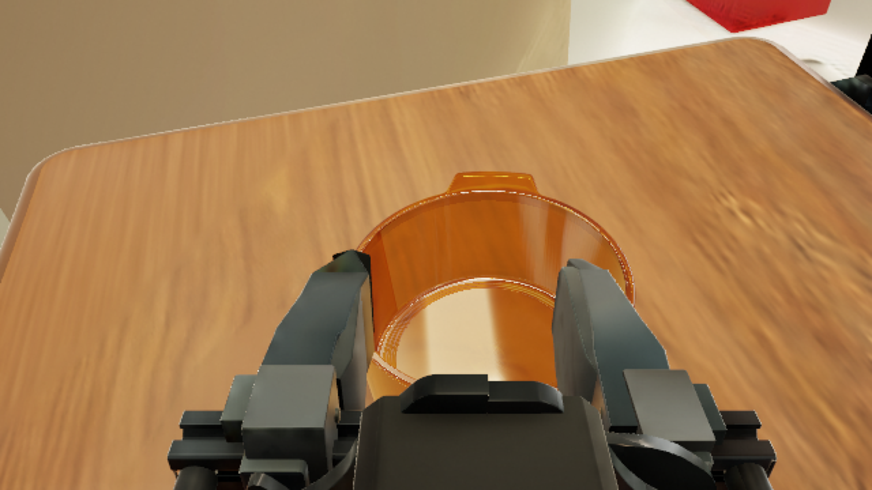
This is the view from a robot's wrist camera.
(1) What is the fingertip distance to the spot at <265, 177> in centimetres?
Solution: About 18.1 cm.
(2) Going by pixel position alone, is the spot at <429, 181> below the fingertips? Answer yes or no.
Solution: No.
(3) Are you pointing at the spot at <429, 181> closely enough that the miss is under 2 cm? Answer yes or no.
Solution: No.
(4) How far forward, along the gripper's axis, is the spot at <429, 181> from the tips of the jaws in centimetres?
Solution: About 14.1 cm.
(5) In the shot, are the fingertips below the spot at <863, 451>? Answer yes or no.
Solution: No.
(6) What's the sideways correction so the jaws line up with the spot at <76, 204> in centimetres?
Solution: Left: 16.4 cm.
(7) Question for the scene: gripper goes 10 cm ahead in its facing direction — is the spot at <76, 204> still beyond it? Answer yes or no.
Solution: Yes.
